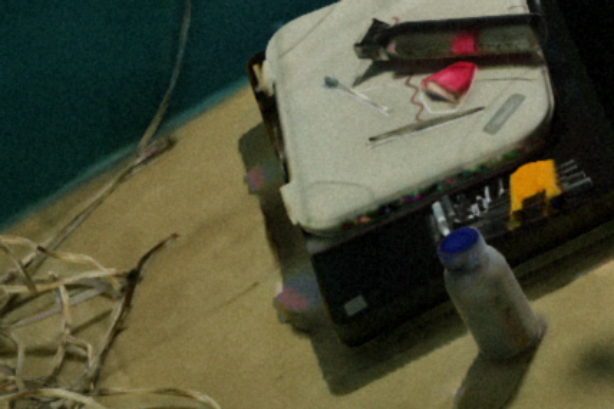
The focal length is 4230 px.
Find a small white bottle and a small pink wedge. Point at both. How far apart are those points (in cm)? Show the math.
Small white bottle: pixel (484, 302), depth ≈ 290.5 cm
Small pink wedge: pixel (454, 79), depth ≈ 307.7 cm
Difference in the image plane ≈ 16.5 cm
Depth difference = 307.7 − 290.5 = 17.2 cm
Straight-line distance = √(difference in the image plane² + depth difference²) = √(16.5² + 17.2²) = 23.8 cm
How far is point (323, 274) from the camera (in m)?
3.030
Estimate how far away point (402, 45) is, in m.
3.108
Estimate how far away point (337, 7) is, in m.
3.226
